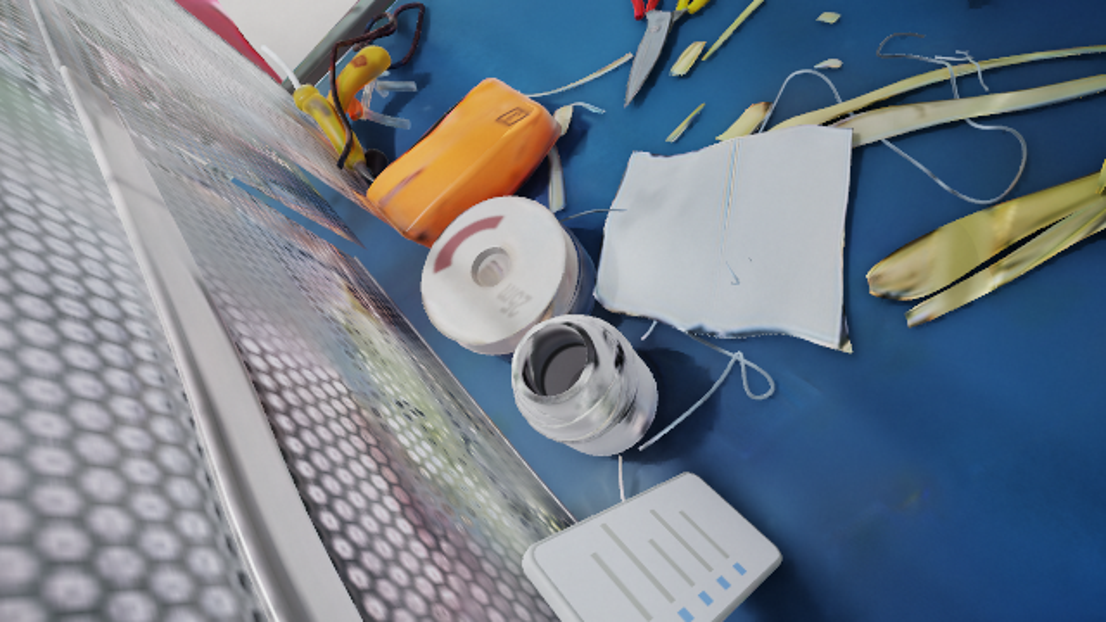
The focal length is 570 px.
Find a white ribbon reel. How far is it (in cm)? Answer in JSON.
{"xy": [481, 308], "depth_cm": 39.8}
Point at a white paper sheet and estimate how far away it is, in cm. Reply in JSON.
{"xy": [673, 230], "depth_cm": 41.7}
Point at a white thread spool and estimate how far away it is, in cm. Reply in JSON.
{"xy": [607, 403], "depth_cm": 31.6}
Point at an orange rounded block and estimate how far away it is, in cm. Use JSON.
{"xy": [417, 190], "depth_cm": 47.2}
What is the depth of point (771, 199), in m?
0.40
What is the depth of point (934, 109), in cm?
37.6
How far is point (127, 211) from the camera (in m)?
0.23
